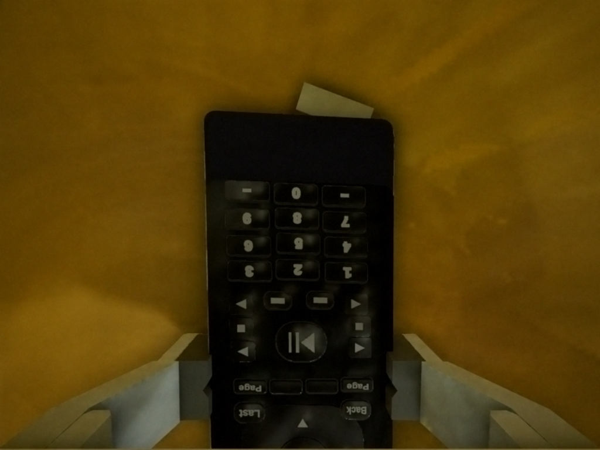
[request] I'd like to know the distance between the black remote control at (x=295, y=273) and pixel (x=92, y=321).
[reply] 8.0 cm.
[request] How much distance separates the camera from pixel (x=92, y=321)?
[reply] 8.0 cm.
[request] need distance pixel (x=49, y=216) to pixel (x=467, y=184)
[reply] 14.2 cm.
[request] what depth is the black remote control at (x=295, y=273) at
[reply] 6.4 cm.
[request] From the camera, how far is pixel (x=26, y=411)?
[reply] 7.4 cm.
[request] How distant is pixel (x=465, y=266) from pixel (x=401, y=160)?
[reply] 4.7 cm.
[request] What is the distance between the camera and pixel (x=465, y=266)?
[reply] 8.1 cm.
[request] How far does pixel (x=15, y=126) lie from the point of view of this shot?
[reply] 6.4 cm.
